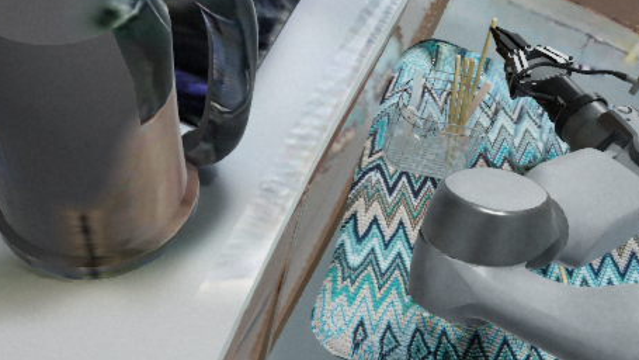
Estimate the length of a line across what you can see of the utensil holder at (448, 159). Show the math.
Actual size: about 14.2 cm
Edge pixels: (397, 103), (475, 151)
Size in pixels = sqrt((475 - 397)^2 + (151 - 103)^2) = 92 px
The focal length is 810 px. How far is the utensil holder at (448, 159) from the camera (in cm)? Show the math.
Distance from the camera = focal length * actual size / size in pixels = 810 * 14.2 / 92 = 125.0 cm
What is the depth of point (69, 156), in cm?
62.9
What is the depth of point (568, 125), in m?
0.97
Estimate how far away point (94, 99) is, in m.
0.59
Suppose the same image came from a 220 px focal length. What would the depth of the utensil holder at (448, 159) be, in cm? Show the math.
Distance from the camera = focal length * actual size / size in pixels = 220 * 14.2 / 92 = 34.0 cm
